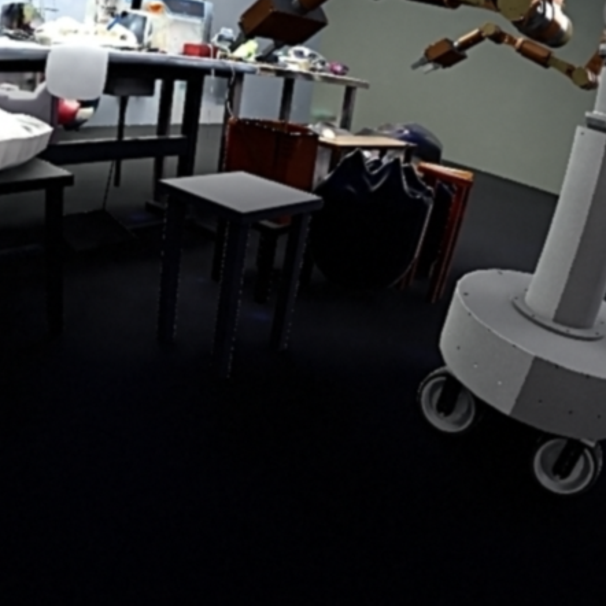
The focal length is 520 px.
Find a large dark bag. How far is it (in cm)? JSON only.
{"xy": [348, 241], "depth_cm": 162.6}
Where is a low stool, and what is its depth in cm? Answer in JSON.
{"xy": [268, 248], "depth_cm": 159.5}
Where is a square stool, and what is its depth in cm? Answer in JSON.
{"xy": [268, 198], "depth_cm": 119.6}
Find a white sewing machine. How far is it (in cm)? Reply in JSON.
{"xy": [188, 28], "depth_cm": 181.6}
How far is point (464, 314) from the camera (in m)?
1.015
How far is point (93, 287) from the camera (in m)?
1.616
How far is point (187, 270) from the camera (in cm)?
184.1
